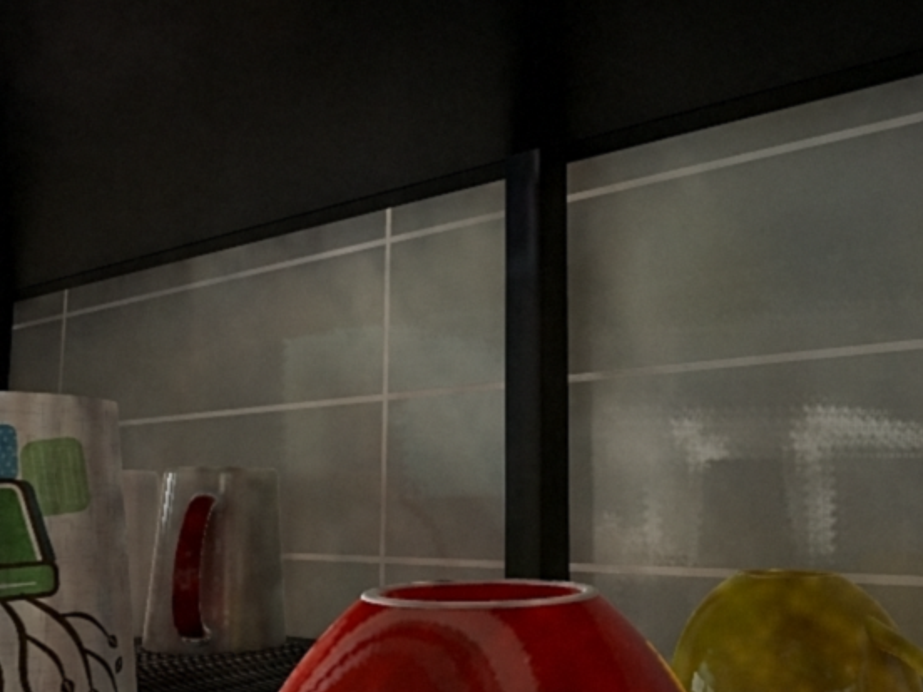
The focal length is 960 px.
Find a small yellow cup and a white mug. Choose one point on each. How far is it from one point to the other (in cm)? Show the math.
Small yellow cup: pixel (758, 632), depth ≈ 33.2 cm
White mug: pixel (201, 513), depth ≈ 56.3 cm
Difference in the image plane ≈ 27.1 cm
Depth difference = 56.3 - 33.2 = 23.1 cm
Distance = √(difference in the image plane² + depth difference²) = √(27.1² + 23.1²) = 35.6 cm
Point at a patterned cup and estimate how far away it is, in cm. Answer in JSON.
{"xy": [22, 575], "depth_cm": 27.9}
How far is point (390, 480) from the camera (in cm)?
60.8
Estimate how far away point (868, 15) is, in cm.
38.7
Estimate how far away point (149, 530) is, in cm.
66.1
